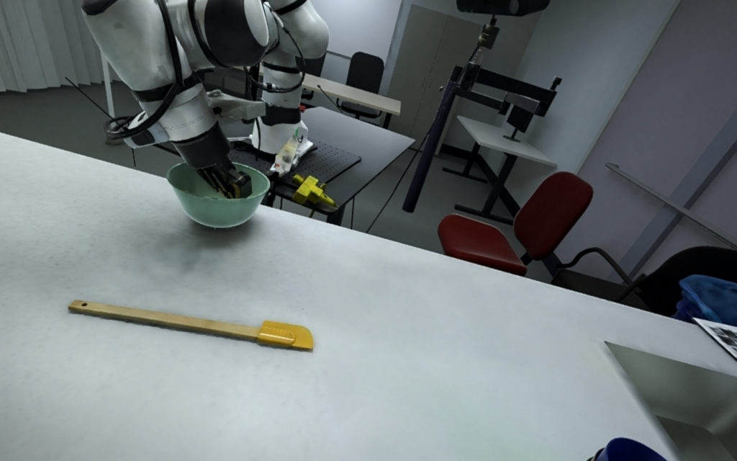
**Question:** Is the spatula at <282, 331> less than 0.2 m from the camera? (Y/N)
**Answer:** N.

**Question:** How far does the camera sit from the red chair at <492, 248>? Tell me briefly.
**Answer:** About 1.899 m from the camera.

**Question:** Depth to pixel <178, 66>, please. Answer in a sentence.
**Answer:** It's roughly 0.426 m from the lens.

**Question:** Which object has the greater depth, pixel <190, 383> or pixel <531, 315>? Tell me briefly.
**Answer:** Pixel <531, 315>, I'd say.

**Question:** Report the point-to-point distance between the red chair at <492, 248> and the spatula at <282, 331>. Answer in a sentence.
**Answer:** The distance is about 1.679 m.

**Question:** Next: pixel <42, 315> or pixel <350, 253>, which is closer to the camera? Tell me briefly.
**Answer:** Pixel <42, 315>, it seems.

**Question:** Tell me how far it is between pixel <350, 253> and pixel <178, 66>. Tell me briefly.
**Answer:** Around 0.398 m.

**Question:** what is distance of pixel <453, 408> to the camera
Answer in a sentence.
**Answer:** Its depth is about 0.412 m.

